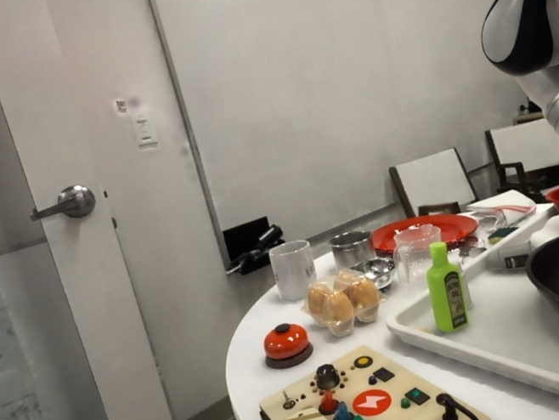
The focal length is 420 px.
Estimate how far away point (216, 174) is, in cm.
162.9
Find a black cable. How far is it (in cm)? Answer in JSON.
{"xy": [445, 397], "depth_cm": 34.8}
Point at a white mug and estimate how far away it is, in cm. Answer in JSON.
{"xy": [293, 254], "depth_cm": 78.0}
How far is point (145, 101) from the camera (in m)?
1.496
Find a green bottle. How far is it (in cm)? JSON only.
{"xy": [445, 312], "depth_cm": 54.9}
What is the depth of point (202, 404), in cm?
160.4
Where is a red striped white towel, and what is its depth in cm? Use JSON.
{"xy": [511, 211], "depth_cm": 92.5}
